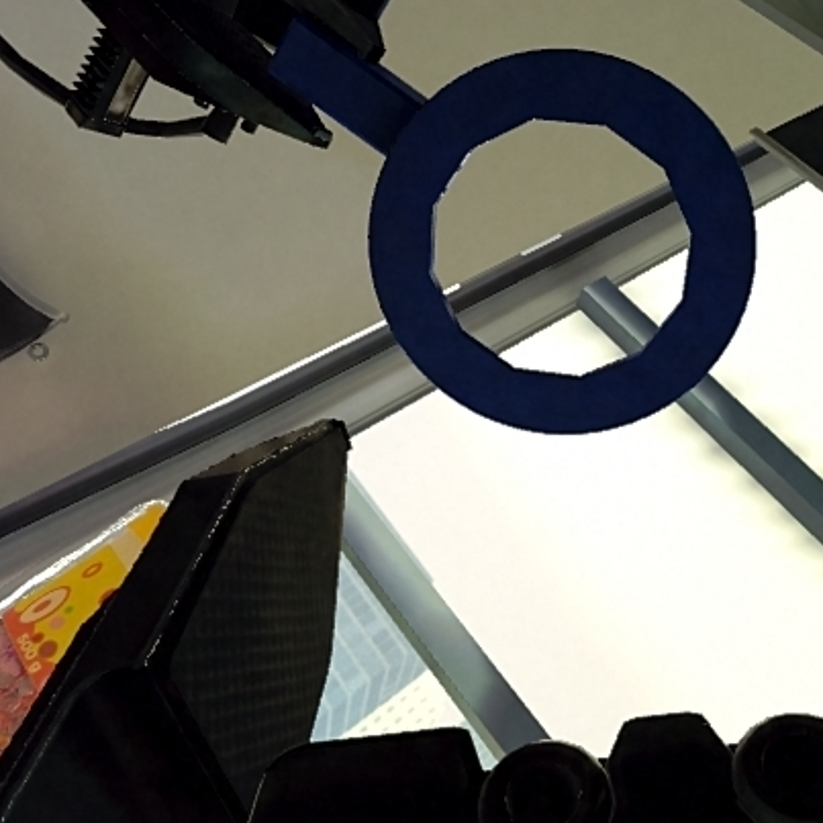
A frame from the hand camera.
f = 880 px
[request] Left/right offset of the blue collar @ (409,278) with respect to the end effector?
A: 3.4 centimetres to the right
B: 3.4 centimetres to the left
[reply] B
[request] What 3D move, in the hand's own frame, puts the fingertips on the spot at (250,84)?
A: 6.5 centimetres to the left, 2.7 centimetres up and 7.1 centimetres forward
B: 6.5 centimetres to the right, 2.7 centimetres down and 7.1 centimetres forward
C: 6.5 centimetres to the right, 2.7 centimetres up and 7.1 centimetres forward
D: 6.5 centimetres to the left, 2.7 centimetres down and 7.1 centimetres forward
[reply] A
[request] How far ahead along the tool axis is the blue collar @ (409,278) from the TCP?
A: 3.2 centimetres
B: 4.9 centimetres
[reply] B
